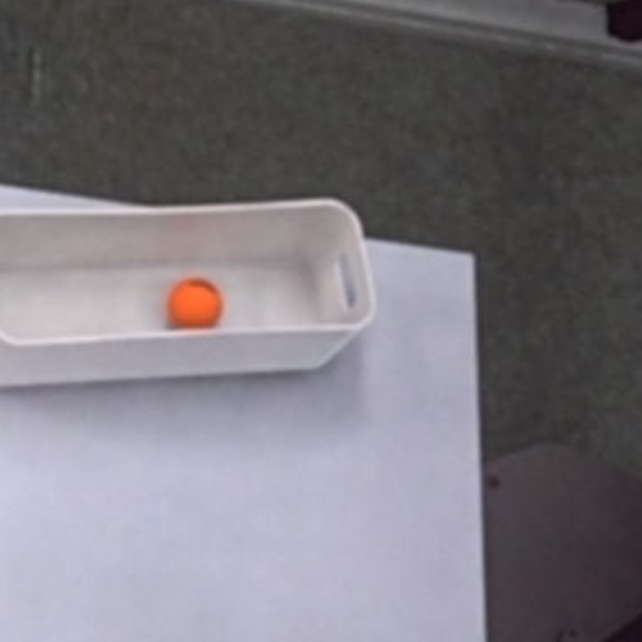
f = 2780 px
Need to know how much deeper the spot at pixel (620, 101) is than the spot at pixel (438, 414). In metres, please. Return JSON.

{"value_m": 1.03}

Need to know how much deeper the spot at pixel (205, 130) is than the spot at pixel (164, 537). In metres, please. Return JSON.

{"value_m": 0.95}

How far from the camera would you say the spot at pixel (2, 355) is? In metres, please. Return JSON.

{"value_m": 1.85}

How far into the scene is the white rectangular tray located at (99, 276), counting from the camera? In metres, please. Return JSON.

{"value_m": 1.97}

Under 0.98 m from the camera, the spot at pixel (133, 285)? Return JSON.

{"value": false}

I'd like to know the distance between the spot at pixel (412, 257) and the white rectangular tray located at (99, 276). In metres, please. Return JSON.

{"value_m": 0.25}

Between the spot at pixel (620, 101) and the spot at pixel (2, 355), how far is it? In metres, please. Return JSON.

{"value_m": 1.35}

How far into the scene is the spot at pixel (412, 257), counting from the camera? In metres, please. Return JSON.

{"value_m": 2.07}

